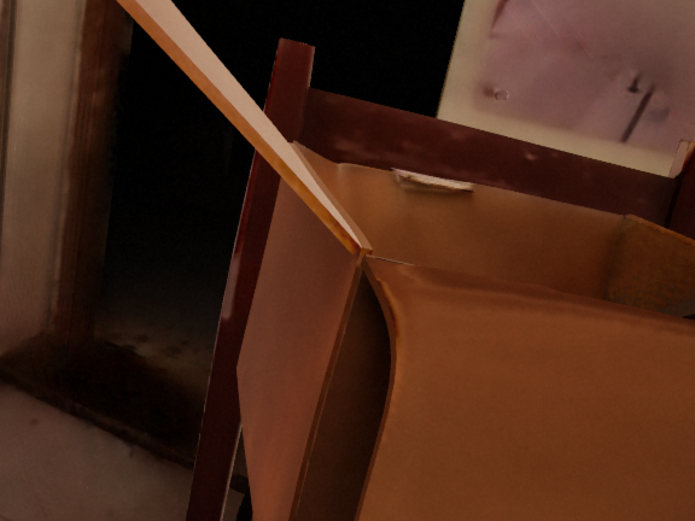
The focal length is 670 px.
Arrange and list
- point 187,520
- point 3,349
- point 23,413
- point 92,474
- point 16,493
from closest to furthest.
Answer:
1. point 187,520
2. point 16,493
3. point 92,474
4. point 23,413
5. point 3,349

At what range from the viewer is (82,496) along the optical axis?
123.9 centimetres

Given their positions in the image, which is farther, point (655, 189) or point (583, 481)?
point (655, 189)

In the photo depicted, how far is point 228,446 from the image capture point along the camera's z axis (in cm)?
57.6

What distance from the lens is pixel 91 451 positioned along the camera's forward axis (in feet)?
4.470

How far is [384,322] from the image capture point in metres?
0.171

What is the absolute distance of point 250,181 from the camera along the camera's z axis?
22.07 inches

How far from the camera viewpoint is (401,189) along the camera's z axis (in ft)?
1.364

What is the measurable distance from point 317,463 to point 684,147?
0.543 meters

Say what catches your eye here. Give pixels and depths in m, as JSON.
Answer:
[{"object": "white paper tag", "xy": [424, 177], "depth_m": 0.411}]

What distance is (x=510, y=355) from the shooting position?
16.1 centimetres

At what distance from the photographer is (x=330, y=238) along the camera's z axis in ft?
0.676

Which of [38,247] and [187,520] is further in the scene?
[38,247]

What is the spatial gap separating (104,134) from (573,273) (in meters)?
1.370

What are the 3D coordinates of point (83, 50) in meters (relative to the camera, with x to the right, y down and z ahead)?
(-0.587, -0.469, 1.465)

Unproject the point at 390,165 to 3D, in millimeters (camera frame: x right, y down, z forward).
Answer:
(36, -81, 578)

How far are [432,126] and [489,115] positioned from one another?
1.155 feet

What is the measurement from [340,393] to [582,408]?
2.37 inches
